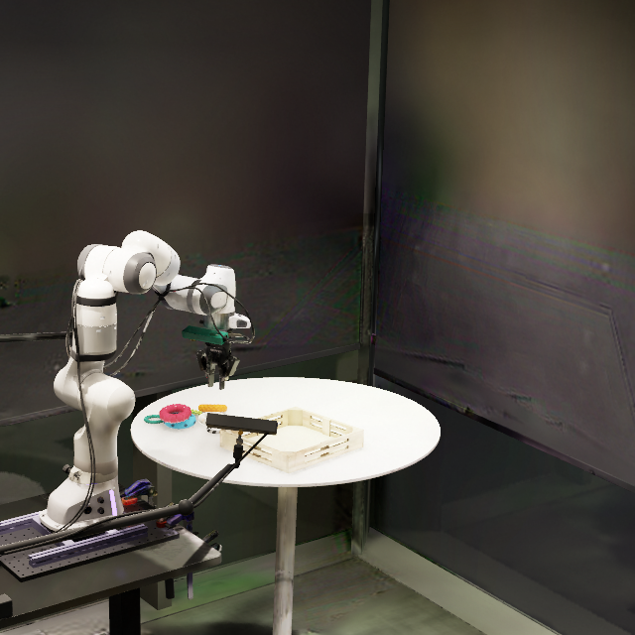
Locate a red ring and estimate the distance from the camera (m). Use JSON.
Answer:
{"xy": [173, 418], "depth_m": 4.489}

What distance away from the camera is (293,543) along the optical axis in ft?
15.265

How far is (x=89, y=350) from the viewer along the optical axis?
152.53 inches

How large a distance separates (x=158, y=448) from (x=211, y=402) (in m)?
0.429

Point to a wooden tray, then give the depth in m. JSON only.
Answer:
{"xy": [287, 454], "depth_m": 4.186}

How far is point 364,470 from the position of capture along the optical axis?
4.225 m

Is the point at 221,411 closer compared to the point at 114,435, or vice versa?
the point at 114,435

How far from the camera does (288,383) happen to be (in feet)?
16.240

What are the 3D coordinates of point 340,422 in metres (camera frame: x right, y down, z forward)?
(0.068, 0.304, 4.444)

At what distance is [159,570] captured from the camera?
3.856 meters

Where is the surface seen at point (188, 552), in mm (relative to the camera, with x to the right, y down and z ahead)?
(-335, 606, 3956)

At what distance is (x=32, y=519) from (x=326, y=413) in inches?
40.78

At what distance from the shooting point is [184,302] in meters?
4.262

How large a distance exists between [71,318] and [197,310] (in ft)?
1.297

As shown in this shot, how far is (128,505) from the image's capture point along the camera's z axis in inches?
165.09

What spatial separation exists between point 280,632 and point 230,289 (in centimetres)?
113.4

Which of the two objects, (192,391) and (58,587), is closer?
(58,587)

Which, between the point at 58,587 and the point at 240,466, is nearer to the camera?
the point at 58,587

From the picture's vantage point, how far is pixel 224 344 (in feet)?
14.300
